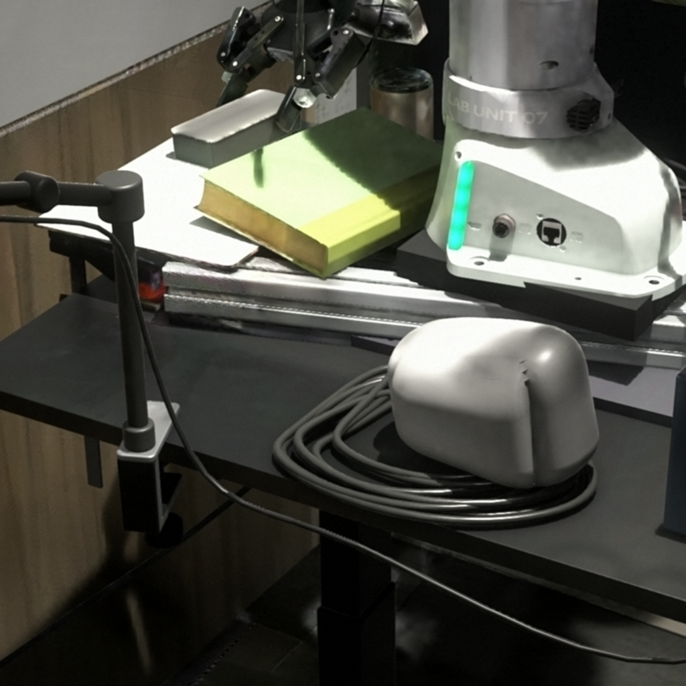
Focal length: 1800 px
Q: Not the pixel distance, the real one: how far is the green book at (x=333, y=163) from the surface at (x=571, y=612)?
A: Approximately 1.31 metres
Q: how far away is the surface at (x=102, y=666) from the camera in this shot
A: Approximately 2.37 metres
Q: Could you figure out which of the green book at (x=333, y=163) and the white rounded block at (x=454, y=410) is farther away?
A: The green book
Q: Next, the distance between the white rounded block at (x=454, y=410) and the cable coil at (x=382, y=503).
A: Approximately 0.08 metres
